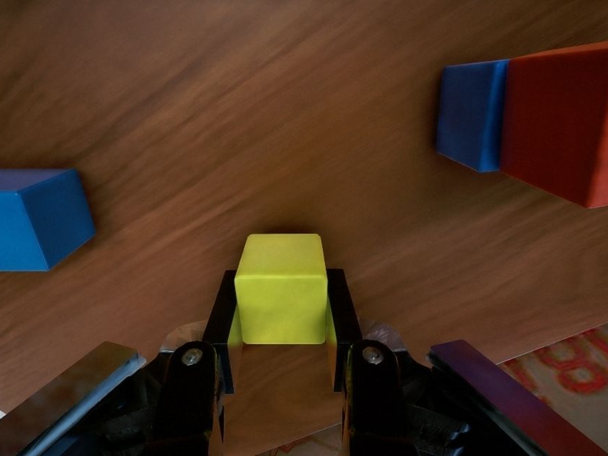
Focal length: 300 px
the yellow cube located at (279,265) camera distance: 4 inches
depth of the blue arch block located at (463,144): 4 inches
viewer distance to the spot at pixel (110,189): 5 inches
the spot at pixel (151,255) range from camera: 5 inches
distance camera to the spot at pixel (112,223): 5 inches
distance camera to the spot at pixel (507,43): 4 inches
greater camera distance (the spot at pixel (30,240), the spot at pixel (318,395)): the spot at pixel (318,395)
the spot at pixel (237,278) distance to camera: 4 inches
